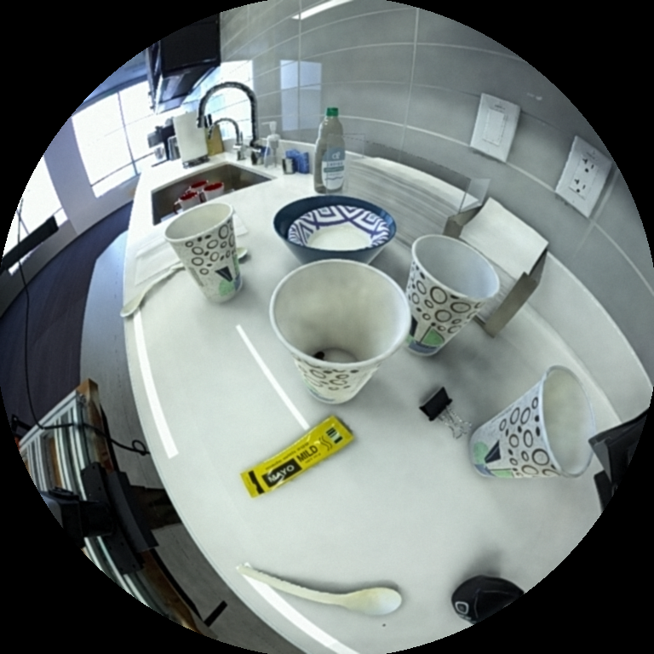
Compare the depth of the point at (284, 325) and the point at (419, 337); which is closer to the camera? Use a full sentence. When the point at (284, 325) and the point at (419, 337) are compared by distance to the camera, the closer is the point at (284, 325).
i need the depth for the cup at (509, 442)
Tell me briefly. The cup at (509, 442) is at a depth of 120 mm.
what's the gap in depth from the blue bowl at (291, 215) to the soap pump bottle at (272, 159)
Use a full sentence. The difference in camera distance, the soap pump bottle at (272, 159) minus the blue bowl at (291, 215), is 290 mm.
